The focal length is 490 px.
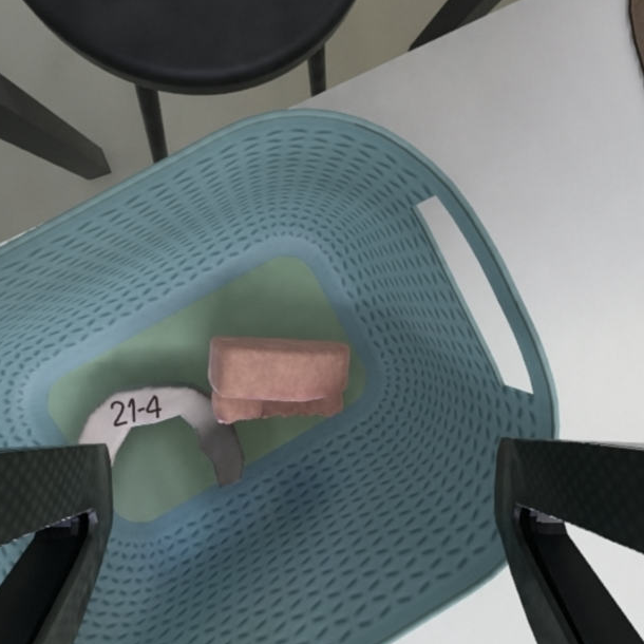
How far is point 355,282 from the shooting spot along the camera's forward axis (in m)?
0.185

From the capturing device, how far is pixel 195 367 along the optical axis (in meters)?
0.186

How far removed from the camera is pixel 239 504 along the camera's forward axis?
7.54 inches

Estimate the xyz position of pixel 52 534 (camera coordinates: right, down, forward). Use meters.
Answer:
(-0.037, 0.029, 0.067)

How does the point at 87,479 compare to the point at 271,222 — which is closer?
the point at 87,479

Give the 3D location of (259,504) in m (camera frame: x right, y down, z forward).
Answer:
(-0.024, 0.069, 0.189)

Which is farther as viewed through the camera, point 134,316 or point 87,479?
point 134,316

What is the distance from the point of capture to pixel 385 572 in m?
0.133

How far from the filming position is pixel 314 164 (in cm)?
12.6

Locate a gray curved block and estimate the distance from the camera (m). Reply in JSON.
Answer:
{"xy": [200, 411], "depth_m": 0.171}

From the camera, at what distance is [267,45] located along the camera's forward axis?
0.432 meters

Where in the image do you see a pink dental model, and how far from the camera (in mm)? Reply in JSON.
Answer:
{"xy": [315, 366], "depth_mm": 158}

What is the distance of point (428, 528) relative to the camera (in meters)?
0.140

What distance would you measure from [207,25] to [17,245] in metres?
0.415

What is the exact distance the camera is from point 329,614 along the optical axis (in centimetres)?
13.0

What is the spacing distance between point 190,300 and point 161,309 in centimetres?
1.1

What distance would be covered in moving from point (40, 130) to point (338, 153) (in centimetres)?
56.6

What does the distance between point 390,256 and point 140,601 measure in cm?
14.6

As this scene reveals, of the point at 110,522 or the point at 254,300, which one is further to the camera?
the point at 254,300
